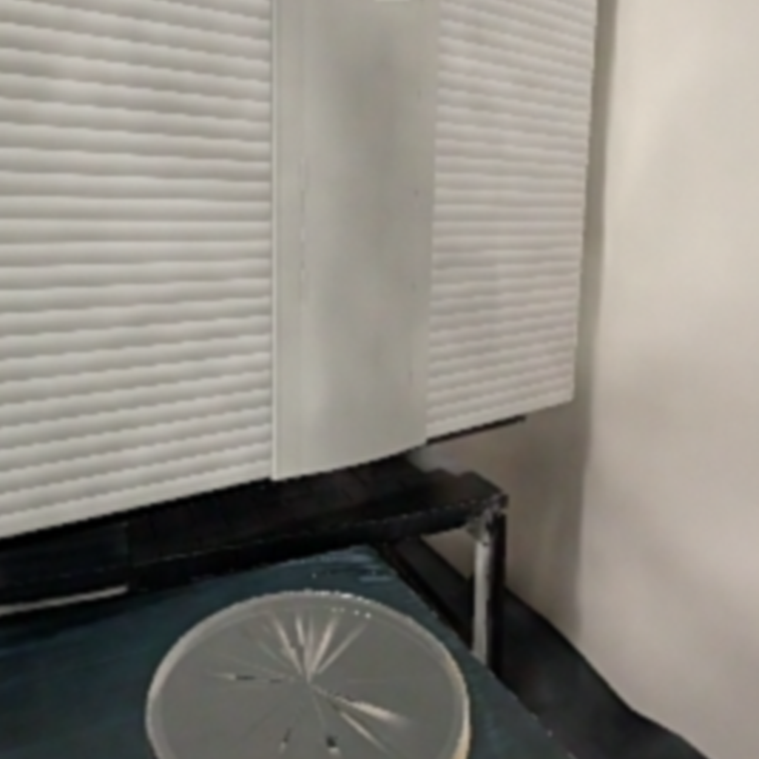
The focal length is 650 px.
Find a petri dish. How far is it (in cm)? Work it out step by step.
Pixel: (342, 706)
Edges: (144, 726), (468, 726)
Size in pixels = 468 - 144 = 324 px
True size ≈ 9.2 cm
Depth = focal length × true size / size in pixels = 650 × 9.2 / 324 = 18.5 cm
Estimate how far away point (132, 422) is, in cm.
23.7
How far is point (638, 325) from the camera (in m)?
0.366
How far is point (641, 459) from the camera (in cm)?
36.9
